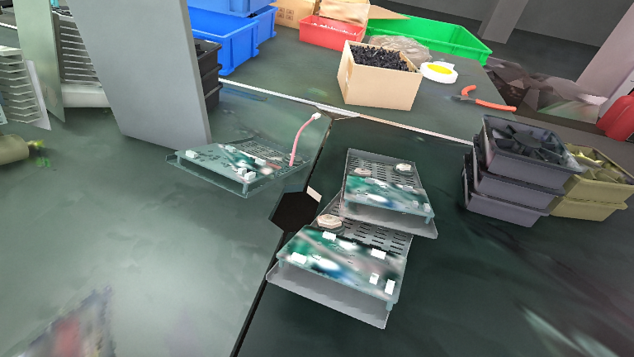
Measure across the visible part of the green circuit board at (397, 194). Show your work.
Actual size ≈ 11.2 cm
Endpoints: (342, 182), (429, 201)
Size in the image = √((429 − 342)² + (201 − 182)²) = 89 px
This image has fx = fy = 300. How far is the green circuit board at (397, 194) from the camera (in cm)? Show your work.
Depth = focal length × actual size ÷ size in the image = 300 × 11.2 ÷ 89 = 37.8 cm
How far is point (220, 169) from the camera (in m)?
0.315
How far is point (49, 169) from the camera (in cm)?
37.4
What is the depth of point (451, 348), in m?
0.282
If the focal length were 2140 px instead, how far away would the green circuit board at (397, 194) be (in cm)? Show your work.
Depth = focal length × actual size ÷ size in the image = 2140 × 11.2 ÷ 89 = 269.3 cm
